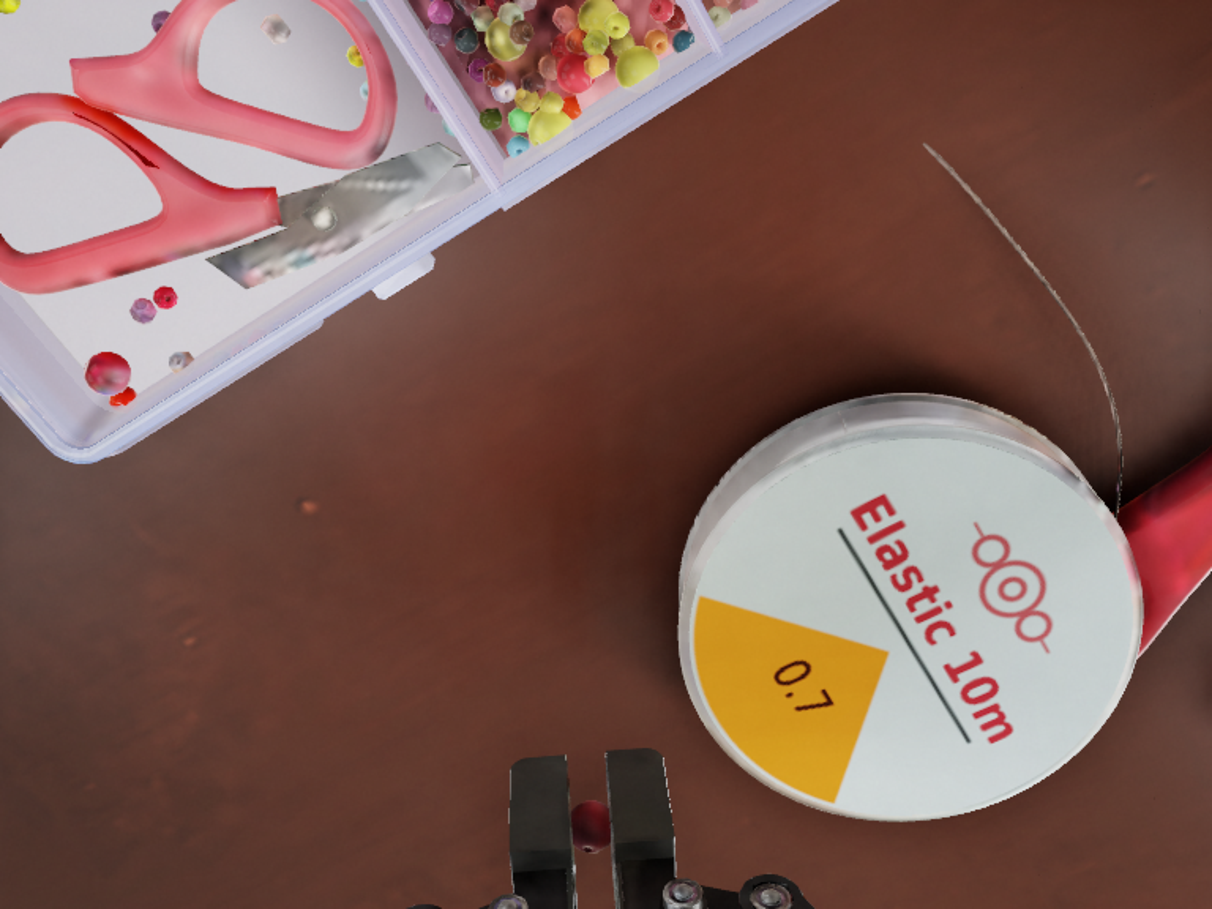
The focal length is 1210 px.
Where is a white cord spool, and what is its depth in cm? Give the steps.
Position in the image: (993, 578)
Edges: (783, 426), (1139, 644)
Span in pixels = √((1139 - 783)² + (644 - 426)²) = 417 px
True span ≈ 6.0 cm
Depth = focal length × true span / span in pixels = 1210 × 6.0 / 417 = 17.4 cm
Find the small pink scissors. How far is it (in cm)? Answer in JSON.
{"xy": [231, 215], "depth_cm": 15.8}
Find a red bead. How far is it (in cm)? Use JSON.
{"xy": [109, 371], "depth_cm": 16.5}
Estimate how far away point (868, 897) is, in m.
0.222
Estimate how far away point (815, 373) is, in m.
0.179
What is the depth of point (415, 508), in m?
0.184
